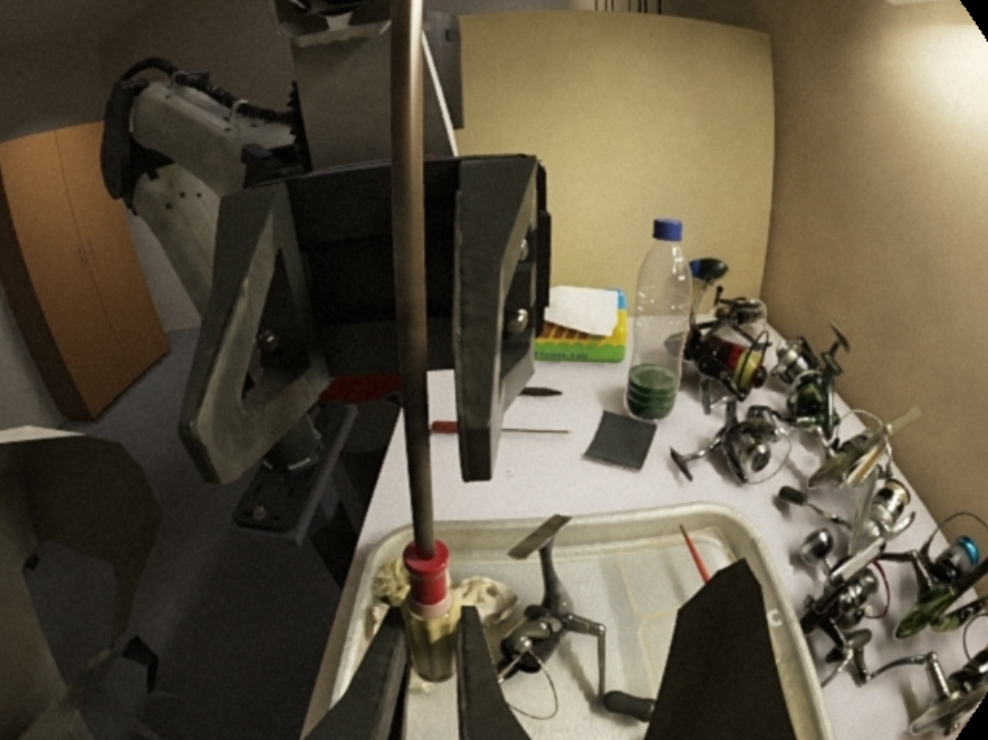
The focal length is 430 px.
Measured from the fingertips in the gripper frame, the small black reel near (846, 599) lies 294 mm to the right, 135 mm down and 31 mm forward.
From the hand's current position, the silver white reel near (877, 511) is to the right.
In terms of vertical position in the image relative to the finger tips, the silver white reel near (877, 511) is further up.
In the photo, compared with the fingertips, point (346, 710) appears lower.
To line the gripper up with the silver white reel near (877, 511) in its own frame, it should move 379 mm to the right and 115 mm down.
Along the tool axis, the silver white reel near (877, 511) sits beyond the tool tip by 91 mm.
